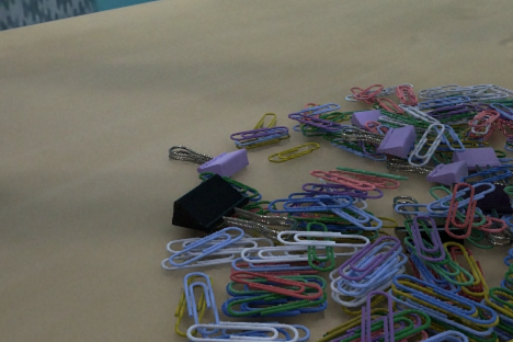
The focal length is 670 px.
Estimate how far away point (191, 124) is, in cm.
32.9
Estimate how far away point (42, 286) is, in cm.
20.1
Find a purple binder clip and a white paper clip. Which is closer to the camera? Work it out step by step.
Purple binder clip: pixel (237, 162), depth ≈ 27.5 cm
White paper clip: pixel (310, 232), depth ≈ 20.9 cm
Compare the depths: 20.9 < 27.5
Answer: white paper clip
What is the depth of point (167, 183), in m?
0.267
